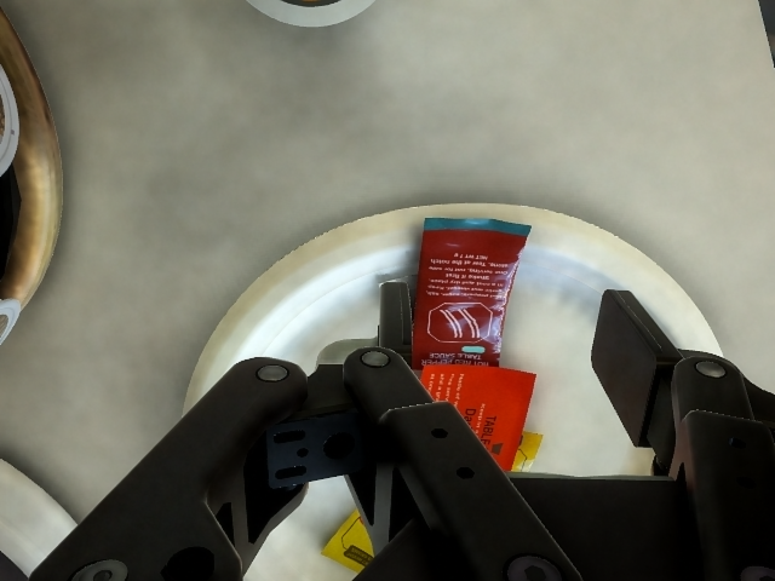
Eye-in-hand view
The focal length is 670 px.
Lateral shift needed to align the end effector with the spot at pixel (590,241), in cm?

right by 4.1 cm

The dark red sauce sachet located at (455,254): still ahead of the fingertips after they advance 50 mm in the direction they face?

yes

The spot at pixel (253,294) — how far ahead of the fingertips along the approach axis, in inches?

2.6 in

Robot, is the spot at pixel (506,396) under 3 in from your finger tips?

no

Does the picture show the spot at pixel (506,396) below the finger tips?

yes

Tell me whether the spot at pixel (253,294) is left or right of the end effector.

left

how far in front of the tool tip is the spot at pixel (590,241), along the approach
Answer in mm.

66 mm

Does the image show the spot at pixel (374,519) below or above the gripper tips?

below

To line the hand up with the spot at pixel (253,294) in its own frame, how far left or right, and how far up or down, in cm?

left by 7.8 cm / down by 2.4 cm

